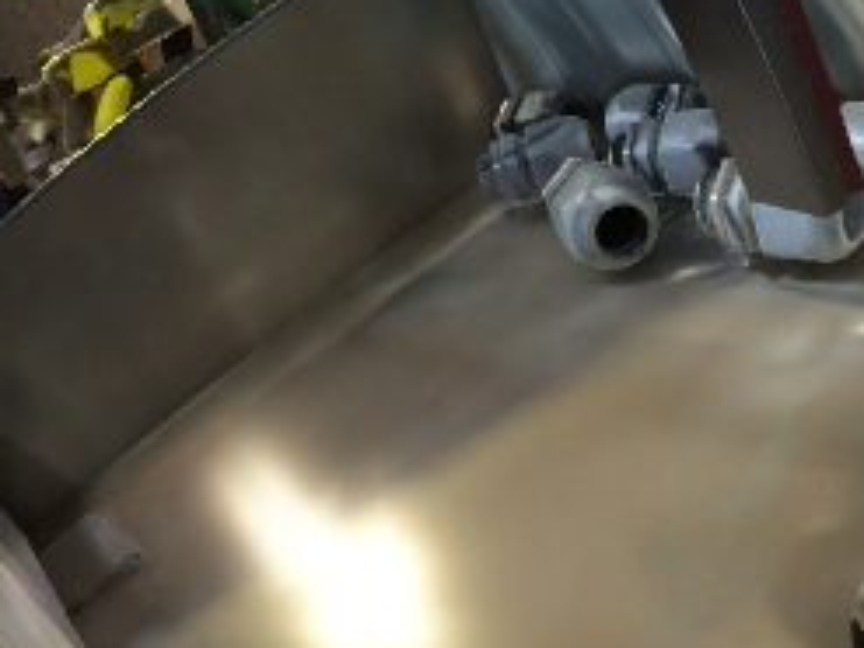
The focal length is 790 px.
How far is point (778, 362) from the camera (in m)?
0.181
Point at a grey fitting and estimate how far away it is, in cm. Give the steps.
Position in the image: (620, 229)
Endpoints: (550, 215), (656, 215)
Apparent size = 656 - 550 = 106 px
Real size: about 3.3 cm
Distance = focal length * real size / apparent size = 790 * 3.3 / 106 = 24.6 cm
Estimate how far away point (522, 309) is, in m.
0.249
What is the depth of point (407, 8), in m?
0.321
